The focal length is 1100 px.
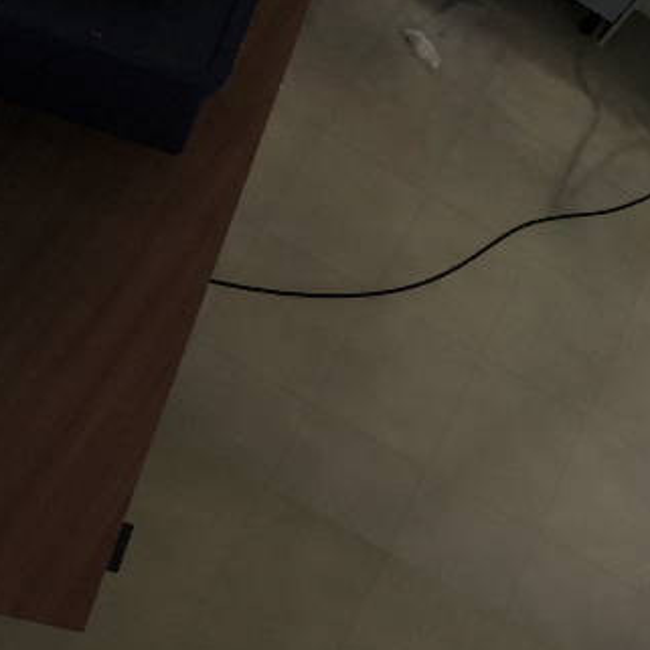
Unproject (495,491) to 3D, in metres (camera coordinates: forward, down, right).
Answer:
(1.962, 0.289, 0.301)

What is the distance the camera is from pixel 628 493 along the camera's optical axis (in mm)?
2009

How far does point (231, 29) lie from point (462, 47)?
1386 millimetres

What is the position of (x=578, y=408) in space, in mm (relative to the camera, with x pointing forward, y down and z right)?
(2028, 154, 468)

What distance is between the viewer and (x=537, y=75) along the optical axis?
2.18m

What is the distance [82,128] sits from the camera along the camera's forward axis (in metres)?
1.02

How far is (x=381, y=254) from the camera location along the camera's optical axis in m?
2.02

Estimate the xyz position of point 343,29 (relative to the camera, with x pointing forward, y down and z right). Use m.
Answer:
(2.115, -0.578, 0.034)

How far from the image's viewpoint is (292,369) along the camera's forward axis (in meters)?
1.94

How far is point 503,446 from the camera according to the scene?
1.98 metres

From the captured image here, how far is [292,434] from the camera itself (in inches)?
75.48

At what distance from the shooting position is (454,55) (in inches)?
84.69

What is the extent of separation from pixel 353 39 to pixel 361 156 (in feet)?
0.81

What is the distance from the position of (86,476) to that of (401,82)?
53.22 inches

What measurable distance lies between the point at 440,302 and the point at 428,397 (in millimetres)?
177

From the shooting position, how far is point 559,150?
214.8cm
